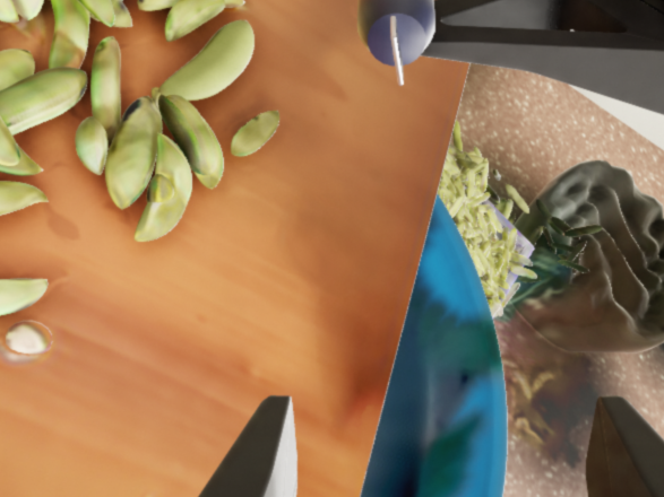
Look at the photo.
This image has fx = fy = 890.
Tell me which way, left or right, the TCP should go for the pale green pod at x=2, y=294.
left
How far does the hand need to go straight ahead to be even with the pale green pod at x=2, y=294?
~0.104 meters
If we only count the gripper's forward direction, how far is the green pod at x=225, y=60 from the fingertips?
~0.202 meters
